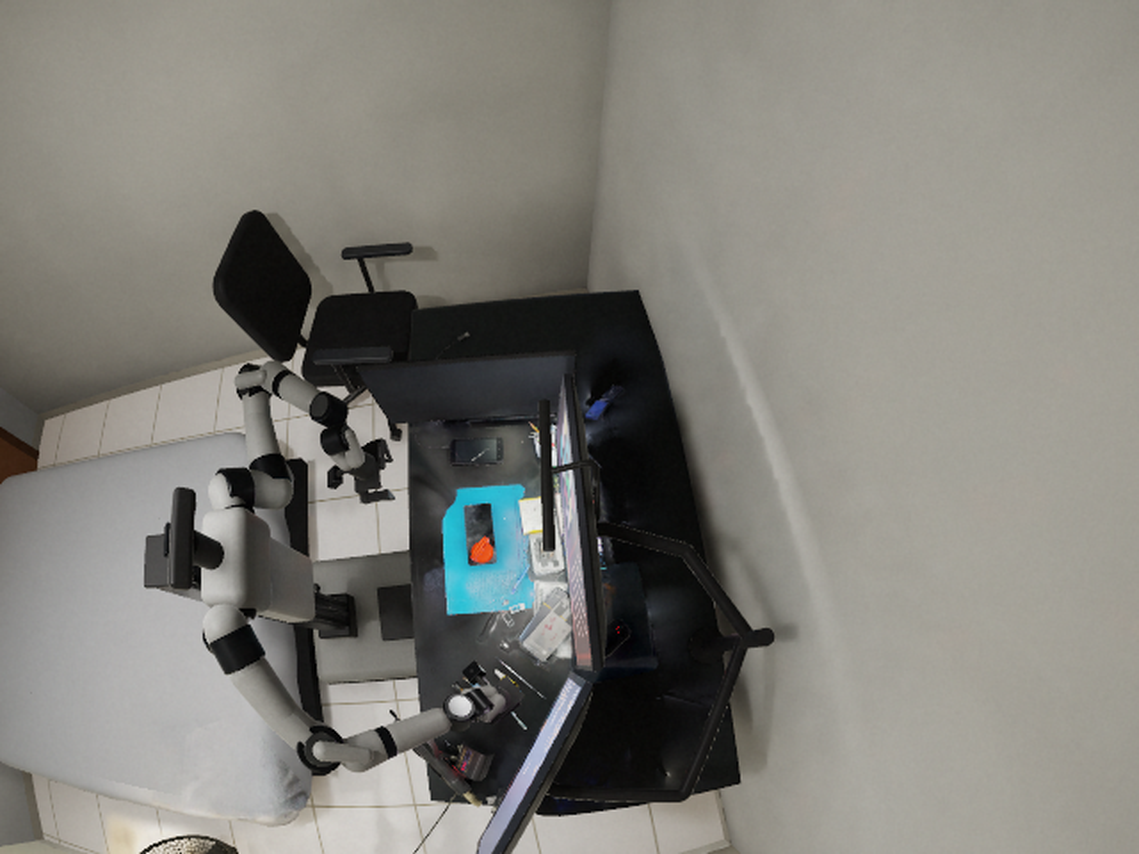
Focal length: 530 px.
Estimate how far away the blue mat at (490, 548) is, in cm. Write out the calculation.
Real span: about 22.0 cm
Endpoints: (443, 552), (526, 546)
Span in the image = sqrt((526 - 443)^2 + (552 - 546)^2) = 83 px
Depth = focal length * real span / span in the image = 530 * 22.0 / 83 = 140.5 cm
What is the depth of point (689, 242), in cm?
121.4
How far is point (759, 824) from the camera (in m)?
1.249
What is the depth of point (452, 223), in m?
2.017
